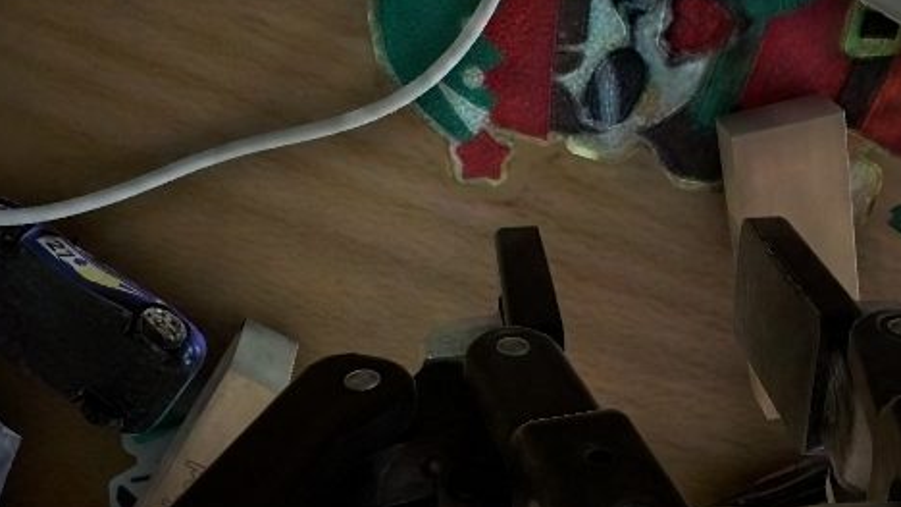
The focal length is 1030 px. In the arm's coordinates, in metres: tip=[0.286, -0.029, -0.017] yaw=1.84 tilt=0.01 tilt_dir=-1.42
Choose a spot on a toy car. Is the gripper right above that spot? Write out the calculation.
Toy car: at (52, 332)
Spot straight below the gripper: (578, 138)
Offset right in the image ≈ -0.121 m
Offset up in the image ≈ -0.033 m
Image right, in the arm's axes = (cos(yaw), sin(yaw)) = (cos(1.84), sin(1.84)) = (-0.266, 0.964)
Image up, in the arm's axes = (-sin(yaw), cos(yaw)) = (-0.964, -0.266)
Move = offset right × image right + offset up × image up = -0.121 × (-0.266, 0.964) + (-0.033) × (-0.964, -0.266) = (0.064, -0.108) m
New position = tip + move = (0.286, -0.029) + (0.064, -0.108) = (0.350, -0.137) m
Length of the move = √(0.064² + (-0.108)²) = 0.126 m
Lined up (within 0.02 m)? 0.126 ≥ 0.02, so no
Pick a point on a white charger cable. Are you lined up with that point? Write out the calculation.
White charger cable: at (289, 135)
Spot straight below the gripper: (578, 138)
Offset right in the image ≈ -0.066 m
Offset up in the image ≈ 0.005 m
Image right, in the arm's axes = (cos(yaw), sin(yaw)) = (cos(1.84), sin(1.84)) = (-0.266, 0.964)
Image up, in the arm's axes = (-sin(yaw), cos(yaw)) = (-0.964, -0.266)
Move = offset right × image right + offset up × image up = -0.066 × (-0.266, 0.964) + 0.005 × (-0.964, -0.266) = (0.013, -0.065) m
New position = tip + move = (0.286, -0.029) + (0.013, -0.065) = (0.299, -0.094) m
Length of the move = √(0.013² + (-0.065)²) = 0.066 m
Lined up (within 0.02 m)? 0.066 ≥ 0.02, so no
